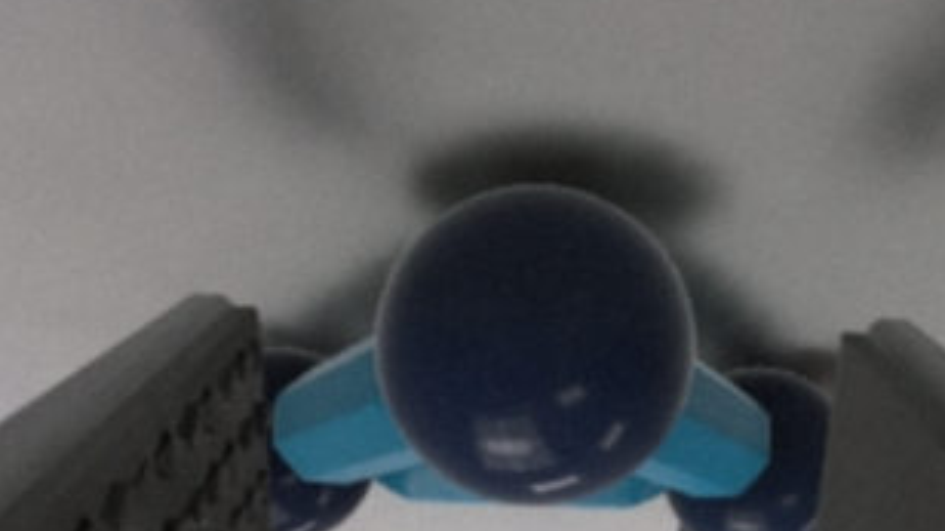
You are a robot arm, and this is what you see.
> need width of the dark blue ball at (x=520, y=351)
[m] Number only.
0.032
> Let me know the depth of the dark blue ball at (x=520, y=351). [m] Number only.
0.093
